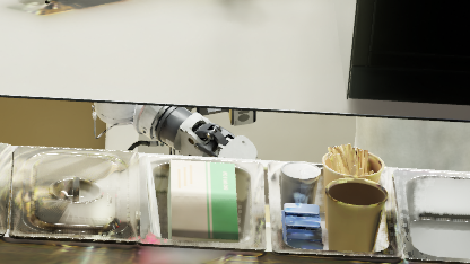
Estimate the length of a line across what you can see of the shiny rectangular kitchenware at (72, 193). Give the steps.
True span ≈ 16.8 cm
Endpoints: (12, 190), (139, 197)
Apparent span = √((139 - 12)² + (197 - 190)²) = 127 px
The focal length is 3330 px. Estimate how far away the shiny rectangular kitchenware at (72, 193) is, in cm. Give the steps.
Depth = focal length · true span / apparent span = 3330 · 16.8 / 127 = 440.5 cm
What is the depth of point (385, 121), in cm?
492.0
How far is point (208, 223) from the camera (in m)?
4.316
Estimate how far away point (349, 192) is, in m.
4.403
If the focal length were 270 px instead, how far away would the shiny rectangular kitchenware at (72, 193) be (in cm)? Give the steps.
Depth = focal length · true span / apparent span = 270 · 16.8 / 127 = 35.7 cm
